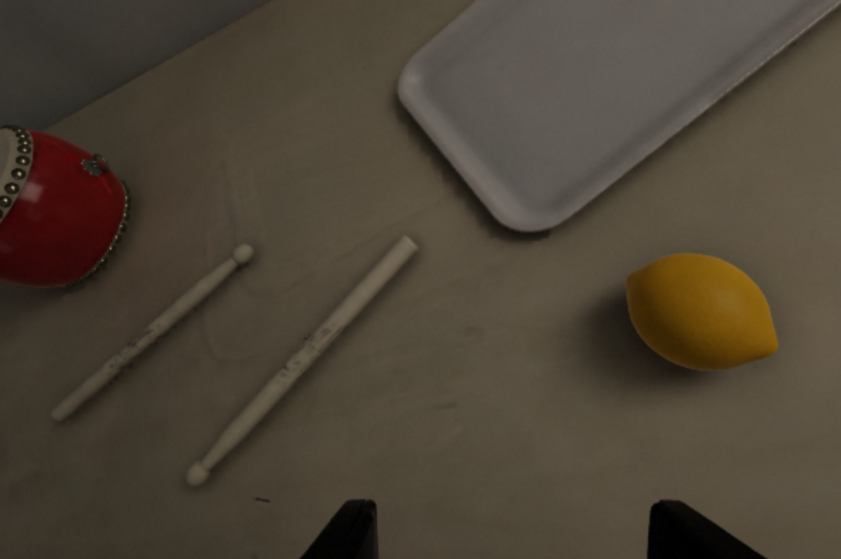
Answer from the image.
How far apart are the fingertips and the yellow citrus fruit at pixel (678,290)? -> 15.1 centimetres
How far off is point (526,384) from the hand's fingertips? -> 18.1 centimetres
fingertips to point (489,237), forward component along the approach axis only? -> 22.9 centimetres
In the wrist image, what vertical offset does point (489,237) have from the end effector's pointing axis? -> Up by 4.8 centimetres
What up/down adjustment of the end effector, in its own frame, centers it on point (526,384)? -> Down by 3.1 centimetres
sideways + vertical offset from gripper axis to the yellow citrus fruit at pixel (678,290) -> Right by 8.6 centimetres, up by 3.3 centimetres
